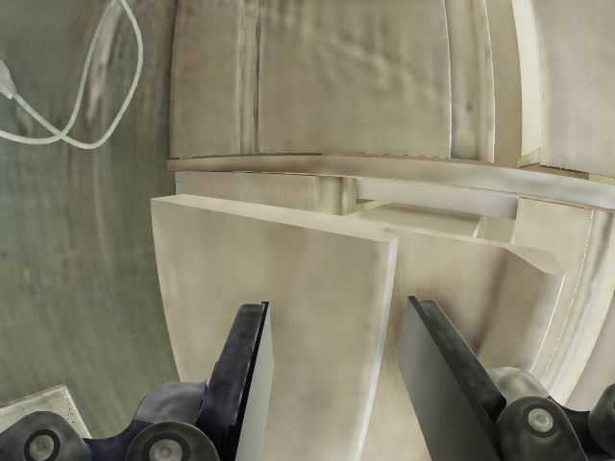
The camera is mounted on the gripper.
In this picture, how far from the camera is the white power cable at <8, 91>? 22.0 cm
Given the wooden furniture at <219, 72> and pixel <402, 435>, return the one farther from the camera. The wooden furniture at <219, 72>
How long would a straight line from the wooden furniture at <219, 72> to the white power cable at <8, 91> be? 30.9 cm
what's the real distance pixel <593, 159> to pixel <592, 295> 11.2 cm
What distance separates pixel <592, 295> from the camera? 16.8 cm
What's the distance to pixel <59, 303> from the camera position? 34.6 cm
